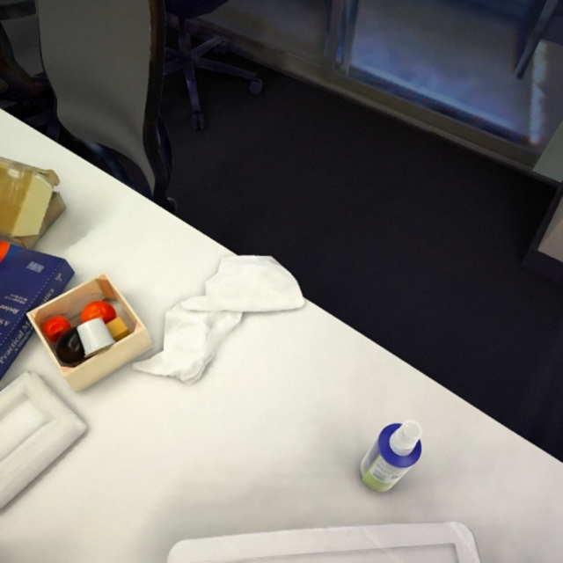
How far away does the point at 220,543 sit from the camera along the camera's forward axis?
51.7 cm

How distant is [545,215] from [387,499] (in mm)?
1682

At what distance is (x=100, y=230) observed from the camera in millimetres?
913

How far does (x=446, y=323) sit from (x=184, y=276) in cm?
113.4

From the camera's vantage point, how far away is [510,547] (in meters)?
0.630

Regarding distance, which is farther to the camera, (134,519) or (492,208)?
(492,208)

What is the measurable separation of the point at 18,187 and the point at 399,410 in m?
0.734

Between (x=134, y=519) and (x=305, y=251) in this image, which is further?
(x=305, y=251)

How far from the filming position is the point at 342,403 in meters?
0.734

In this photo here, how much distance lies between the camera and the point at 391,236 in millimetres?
1915

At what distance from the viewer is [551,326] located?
1700 mm

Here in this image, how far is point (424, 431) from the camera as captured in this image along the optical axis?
2.342 feet

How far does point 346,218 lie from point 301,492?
1.428 m

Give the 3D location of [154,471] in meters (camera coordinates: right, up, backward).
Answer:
(-0.176, -0.263, -0.669)

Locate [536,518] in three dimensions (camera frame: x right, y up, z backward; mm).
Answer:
(342, -319, -651)

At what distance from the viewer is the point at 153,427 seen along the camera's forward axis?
2.310 feet

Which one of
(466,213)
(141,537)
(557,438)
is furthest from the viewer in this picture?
(466,213)
